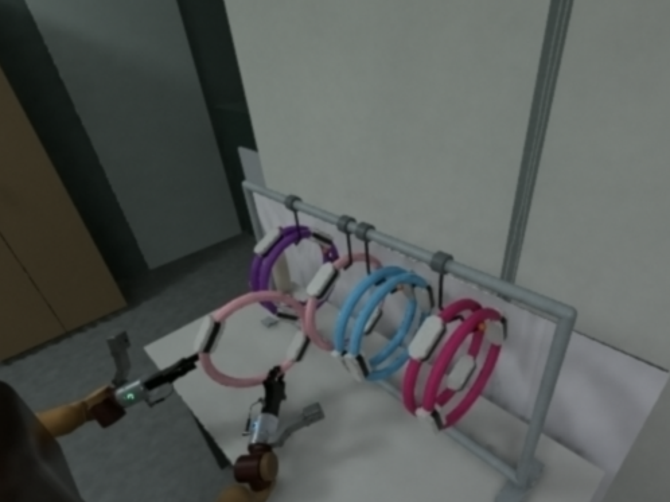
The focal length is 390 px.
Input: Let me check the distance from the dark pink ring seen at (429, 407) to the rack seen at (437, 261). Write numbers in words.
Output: two hundred seventy-one millimetres
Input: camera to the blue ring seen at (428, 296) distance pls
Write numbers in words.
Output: nine hundred forty millimetres
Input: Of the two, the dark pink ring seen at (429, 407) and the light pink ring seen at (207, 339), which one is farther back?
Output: the light pink ring
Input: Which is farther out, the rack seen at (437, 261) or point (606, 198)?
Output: point (606, 198)
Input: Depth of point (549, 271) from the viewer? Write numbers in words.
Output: one thousand twenty-four millimetres
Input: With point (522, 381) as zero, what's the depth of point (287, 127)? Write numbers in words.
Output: seven hundred ninety-six millimetres
